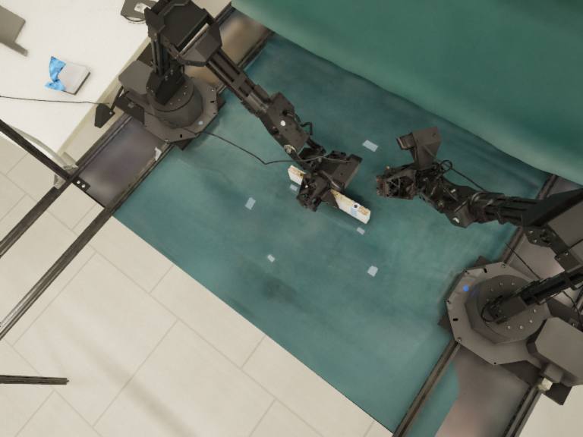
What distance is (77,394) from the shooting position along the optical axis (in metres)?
1.690

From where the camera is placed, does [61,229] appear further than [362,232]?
Yes

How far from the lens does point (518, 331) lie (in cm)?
82.4

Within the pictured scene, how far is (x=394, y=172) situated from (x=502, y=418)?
0.541 metres

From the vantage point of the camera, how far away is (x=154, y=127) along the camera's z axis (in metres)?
1.173

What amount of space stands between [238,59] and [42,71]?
2.066ft

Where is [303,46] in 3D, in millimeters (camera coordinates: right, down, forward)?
(34, -496, 1252)

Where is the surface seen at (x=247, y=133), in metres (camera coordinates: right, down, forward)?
(-0.118, -0.229, 1.175)

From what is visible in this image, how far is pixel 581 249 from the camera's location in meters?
0.511

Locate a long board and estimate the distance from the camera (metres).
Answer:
(356,212), 1.018 metres

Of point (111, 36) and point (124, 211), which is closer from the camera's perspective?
point (124, 211)

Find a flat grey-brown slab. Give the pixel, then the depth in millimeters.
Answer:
(12,20), 1442 millimeters

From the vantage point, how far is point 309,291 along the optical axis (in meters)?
0.999

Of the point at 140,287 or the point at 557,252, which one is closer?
the point at 557,252

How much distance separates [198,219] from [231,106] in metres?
0.344

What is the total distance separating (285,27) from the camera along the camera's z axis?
1251 millimetres

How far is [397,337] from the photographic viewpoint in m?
0.942

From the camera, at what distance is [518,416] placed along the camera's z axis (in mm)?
846

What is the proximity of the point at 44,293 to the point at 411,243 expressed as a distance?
63.24 inches
